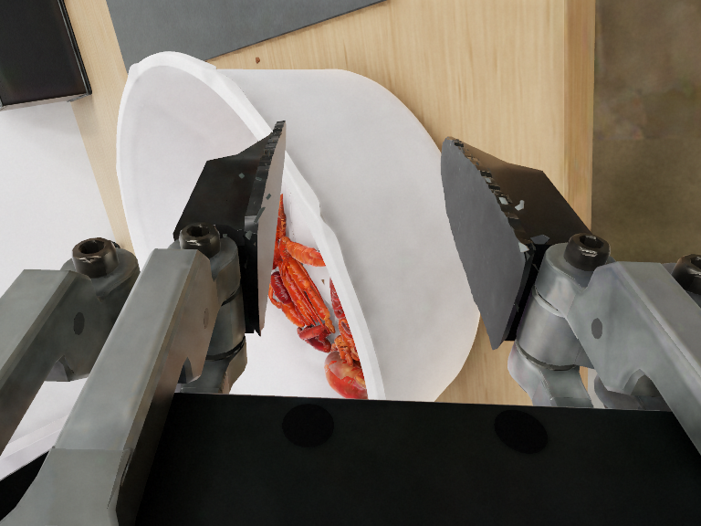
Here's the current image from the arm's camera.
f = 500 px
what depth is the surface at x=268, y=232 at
86 mm.

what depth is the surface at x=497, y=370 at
251 mm.

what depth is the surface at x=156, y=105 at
258 mm.

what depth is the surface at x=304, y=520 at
38 mm.

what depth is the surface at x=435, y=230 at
203 mm.

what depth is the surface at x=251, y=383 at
340 mm.

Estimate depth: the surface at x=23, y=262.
662 mm.

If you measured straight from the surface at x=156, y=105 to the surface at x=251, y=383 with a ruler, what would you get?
188 mm.

